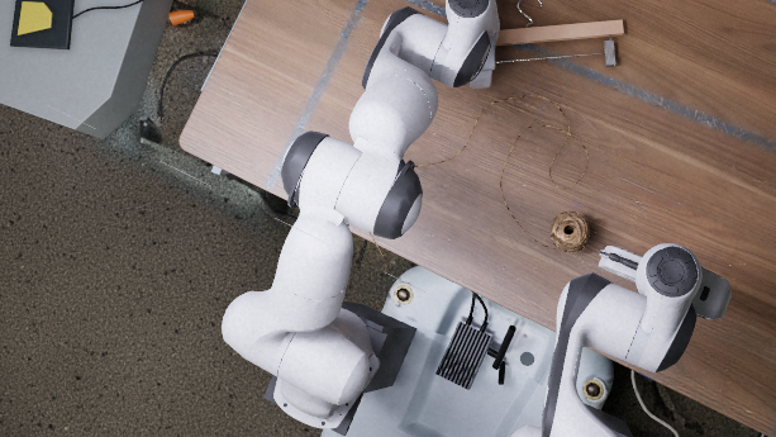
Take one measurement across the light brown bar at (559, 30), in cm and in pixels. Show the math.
Actual size: about 20.3 cm
Edge pixels: (515, 29), (623, 32)
Apparent size = sqrt((623 - 515)^2 + (32 - 29)^2) = 108 px
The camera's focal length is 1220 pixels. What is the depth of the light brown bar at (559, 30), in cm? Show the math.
Depth = focal length * actual size / apparent size = 1220 * 20.3 / 108 = 229.3 cm
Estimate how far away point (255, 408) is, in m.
3.194
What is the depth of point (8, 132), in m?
3.445
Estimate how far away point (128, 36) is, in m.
3.211
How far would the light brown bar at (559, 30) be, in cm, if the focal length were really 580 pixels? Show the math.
Depth = focal length * actual size / apparent size = 580 * 20.3 / 108 = 109.0 cm
